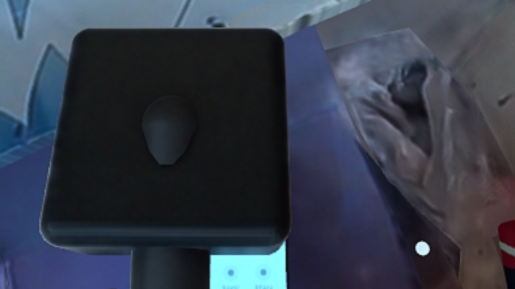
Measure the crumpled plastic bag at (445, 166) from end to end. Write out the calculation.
True span ≈ 16.4 cm
Endpoints: (371, 36), (503, 266)
Span in the image = √((503 - 371)² + (266 - 36)²) = 265 px
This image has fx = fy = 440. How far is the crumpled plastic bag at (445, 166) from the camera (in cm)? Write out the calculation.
Distance from the camera = focal length · true span / span in the image = 440 · 16.4 / 265 = 27.2 cm
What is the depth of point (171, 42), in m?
0.083
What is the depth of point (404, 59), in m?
0.259
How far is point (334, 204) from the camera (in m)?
0.231
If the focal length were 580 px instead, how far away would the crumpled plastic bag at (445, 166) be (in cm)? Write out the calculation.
Distance from the camera = focal length · true span / span in the image = 580 · 16.4 / 265 = 35.9 cm
